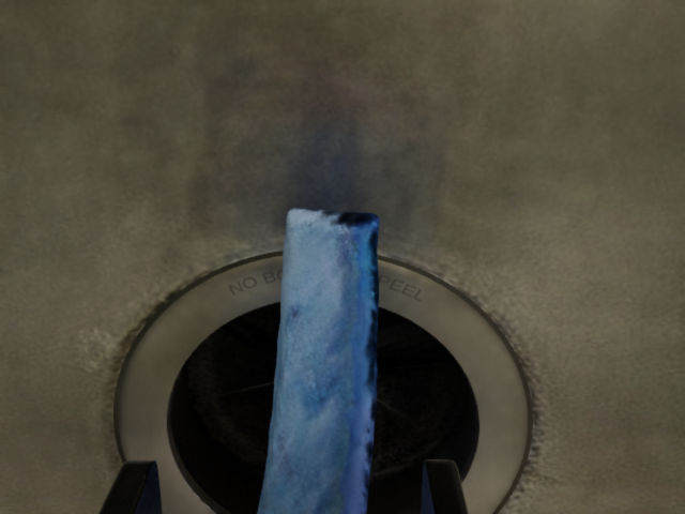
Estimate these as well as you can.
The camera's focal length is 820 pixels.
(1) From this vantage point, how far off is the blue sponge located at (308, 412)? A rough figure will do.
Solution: 14cm.
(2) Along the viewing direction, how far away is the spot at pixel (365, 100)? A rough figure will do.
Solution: 19cm.
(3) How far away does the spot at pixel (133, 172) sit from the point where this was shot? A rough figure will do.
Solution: 19cm.
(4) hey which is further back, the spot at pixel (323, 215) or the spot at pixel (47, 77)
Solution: The spot at pixel (47, 77).
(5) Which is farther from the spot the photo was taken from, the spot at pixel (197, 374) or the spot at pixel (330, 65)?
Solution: The spot at pixel (197, 374).
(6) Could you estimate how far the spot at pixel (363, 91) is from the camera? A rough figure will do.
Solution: 18cm.
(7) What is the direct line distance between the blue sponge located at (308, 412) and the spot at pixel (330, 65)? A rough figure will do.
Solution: 8cm.
